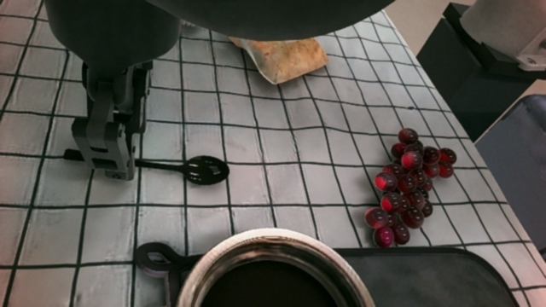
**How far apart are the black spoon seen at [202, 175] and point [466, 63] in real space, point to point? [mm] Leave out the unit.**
525

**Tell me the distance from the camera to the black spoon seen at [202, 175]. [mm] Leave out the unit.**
345

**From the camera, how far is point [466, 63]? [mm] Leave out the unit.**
651

